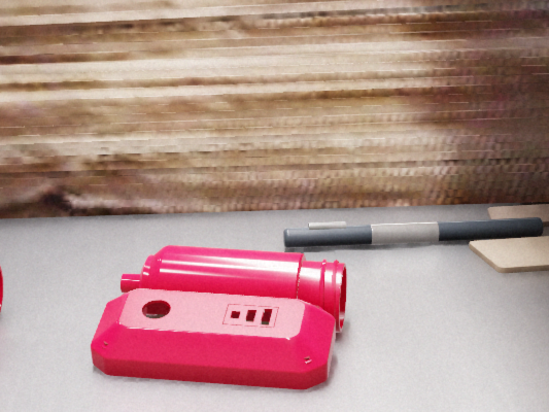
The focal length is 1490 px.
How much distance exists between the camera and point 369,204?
0.746m

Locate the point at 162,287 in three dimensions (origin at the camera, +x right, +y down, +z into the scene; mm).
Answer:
(-45, 33, 601)

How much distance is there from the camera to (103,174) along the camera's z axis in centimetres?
72.7

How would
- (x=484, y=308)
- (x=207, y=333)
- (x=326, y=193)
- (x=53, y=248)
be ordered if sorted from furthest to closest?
(x=326, y=193)
(x=53, y=248)
(x=484, y=308)
(x=207, y=333)

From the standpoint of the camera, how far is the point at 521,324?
618mm

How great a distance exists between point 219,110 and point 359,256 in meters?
0.101

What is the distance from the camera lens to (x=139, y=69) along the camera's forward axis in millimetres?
713

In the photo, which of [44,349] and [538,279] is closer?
[44,349]

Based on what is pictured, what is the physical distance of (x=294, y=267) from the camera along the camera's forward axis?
1.962 feet

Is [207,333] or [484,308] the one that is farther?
[484,308]

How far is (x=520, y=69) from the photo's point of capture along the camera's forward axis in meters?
0.741

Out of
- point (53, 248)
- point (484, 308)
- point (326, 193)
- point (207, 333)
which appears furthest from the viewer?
point (326, 193)

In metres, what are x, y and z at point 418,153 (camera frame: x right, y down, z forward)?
(0.071, -0.026, 0.739)

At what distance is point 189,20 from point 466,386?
0.250 m

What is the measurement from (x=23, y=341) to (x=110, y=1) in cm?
18.2

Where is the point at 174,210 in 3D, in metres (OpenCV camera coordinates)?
(-0.049, 0.002, 0.736)

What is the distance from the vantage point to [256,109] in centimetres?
72.3

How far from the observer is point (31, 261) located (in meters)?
0.680

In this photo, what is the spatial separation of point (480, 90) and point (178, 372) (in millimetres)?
251

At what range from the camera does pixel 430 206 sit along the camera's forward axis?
75.0 centimetres

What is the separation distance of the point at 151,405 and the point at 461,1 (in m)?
0.293

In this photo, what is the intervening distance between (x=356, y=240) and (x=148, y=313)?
130 millimetres

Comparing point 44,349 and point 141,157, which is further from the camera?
point 141,157
